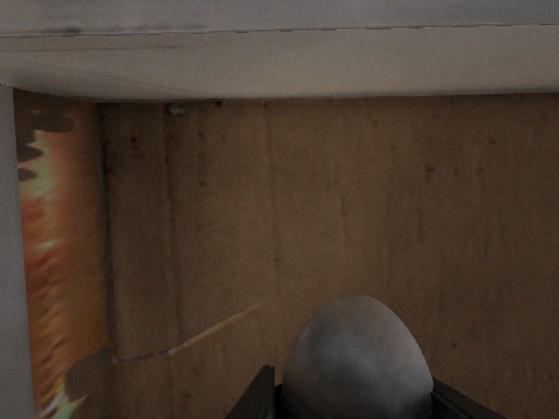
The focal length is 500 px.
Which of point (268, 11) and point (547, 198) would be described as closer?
point (268, 11)

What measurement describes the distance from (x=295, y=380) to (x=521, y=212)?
0.126 metres

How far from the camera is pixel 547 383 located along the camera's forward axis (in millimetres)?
192

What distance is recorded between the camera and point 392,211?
19.1cm

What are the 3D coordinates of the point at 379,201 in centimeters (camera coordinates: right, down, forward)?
(3.8, -0.3, 19.1)

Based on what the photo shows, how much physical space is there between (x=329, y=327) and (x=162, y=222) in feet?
0.372

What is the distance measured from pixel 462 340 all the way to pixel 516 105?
91 millimetres

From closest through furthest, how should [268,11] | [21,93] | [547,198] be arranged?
[268,11] → [21,93] → [547,198]

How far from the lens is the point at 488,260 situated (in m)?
0.189

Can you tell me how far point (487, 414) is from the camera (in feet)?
0.265

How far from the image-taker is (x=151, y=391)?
0.662 ft

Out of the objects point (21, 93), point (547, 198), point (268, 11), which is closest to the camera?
point (268, 11)

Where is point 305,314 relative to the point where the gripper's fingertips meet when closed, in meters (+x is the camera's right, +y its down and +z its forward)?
(-0.003, 0.001, 0.077)

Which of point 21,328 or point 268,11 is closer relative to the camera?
point 268,11

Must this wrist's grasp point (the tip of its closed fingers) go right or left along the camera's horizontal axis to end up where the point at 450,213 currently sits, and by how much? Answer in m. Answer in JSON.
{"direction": "right", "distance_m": 0.052}

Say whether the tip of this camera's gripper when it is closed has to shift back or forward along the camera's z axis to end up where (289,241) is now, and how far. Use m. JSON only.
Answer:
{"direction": "forward", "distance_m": 0.075}

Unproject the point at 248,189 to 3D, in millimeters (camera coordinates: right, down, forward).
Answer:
(-12, -8, 195)

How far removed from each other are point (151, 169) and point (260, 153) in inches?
1.69

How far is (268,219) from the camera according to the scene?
0.196m

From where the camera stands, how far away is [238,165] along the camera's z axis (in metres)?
0.194

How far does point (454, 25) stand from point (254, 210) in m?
0.121

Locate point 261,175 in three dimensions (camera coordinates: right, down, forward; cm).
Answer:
(-0.7, -1.3, 19.4)

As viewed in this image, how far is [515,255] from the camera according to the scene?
0.617 feet

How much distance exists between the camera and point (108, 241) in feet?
0.635

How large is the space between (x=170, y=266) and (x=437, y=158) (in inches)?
4.36

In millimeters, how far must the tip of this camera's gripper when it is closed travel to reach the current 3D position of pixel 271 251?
81

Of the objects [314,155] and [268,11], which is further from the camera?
[314,155]
